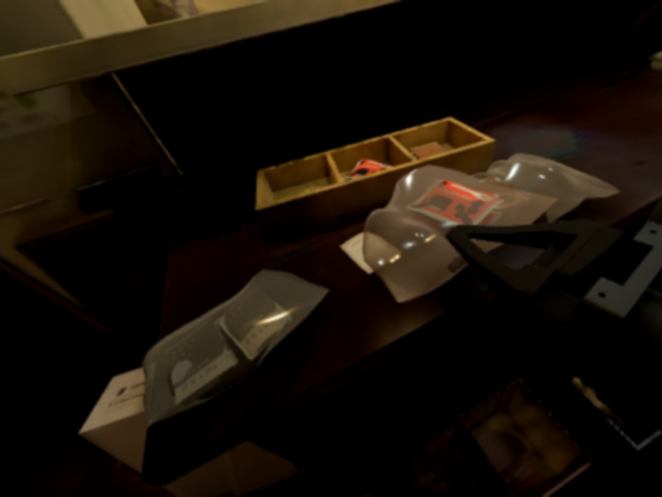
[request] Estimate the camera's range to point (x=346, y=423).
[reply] Approximately 0.871 m.
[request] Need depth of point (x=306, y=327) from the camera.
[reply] Approximately 0.262 m.
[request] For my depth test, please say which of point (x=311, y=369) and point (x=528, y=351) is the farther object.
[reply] Point (x=311, y=369).
